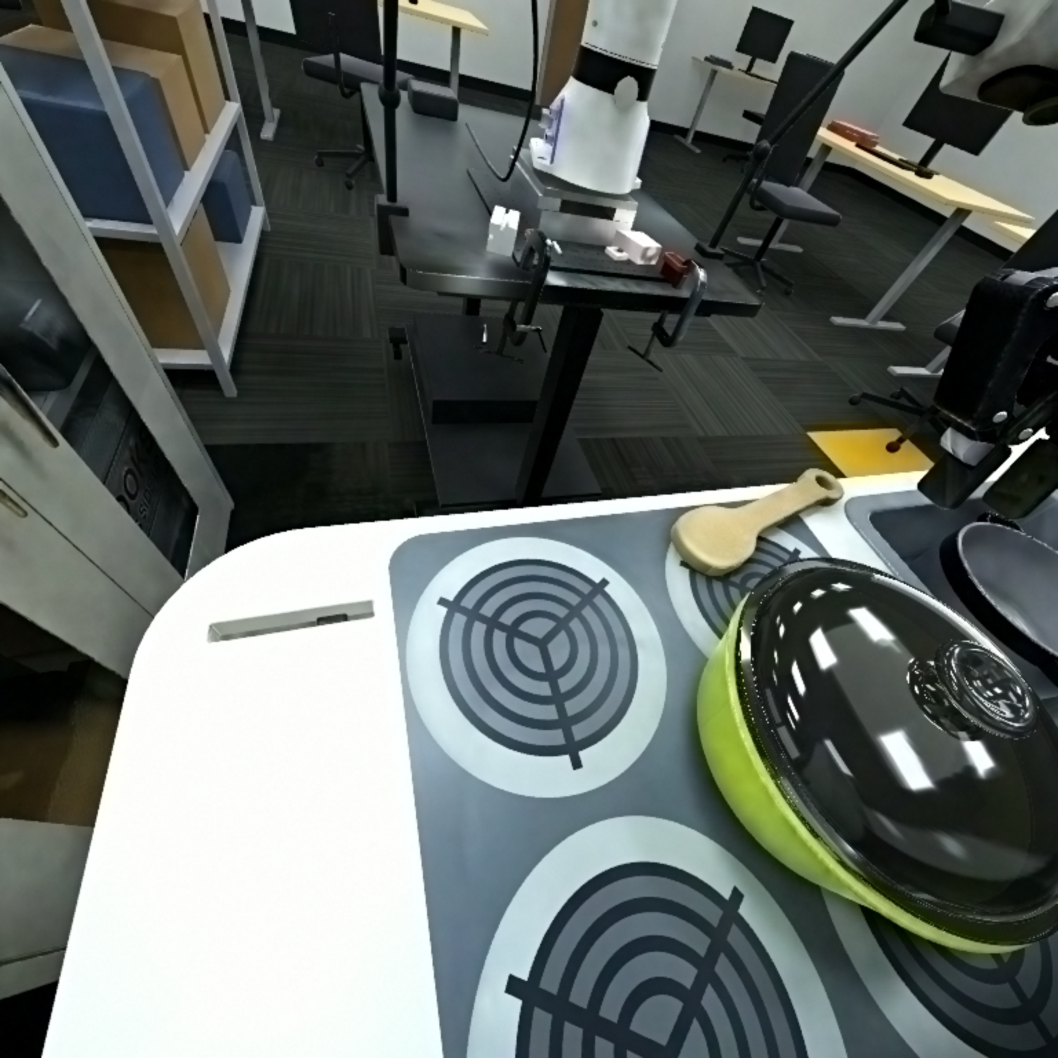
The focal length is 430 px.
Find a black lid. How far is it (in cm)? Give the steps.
Position in the image: (850, 653)
Edges: (822, 842), (1006, 657)
Size in pixels = sqrt((1006 - 822)^2 + (842 - 657)^2) = 261 px
Physical size: about 7.9 cm
Depth = focal length * physical size / size in pixels = 430 * 7.9 / 261 = 13.0 cm
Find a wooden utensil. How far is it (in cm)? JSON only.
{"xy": [734, 529], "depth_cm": 25.0}
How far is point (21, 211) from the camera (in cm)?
53.9
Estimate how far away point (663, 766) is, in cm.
17.4
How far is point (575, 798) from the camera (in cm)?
16.1
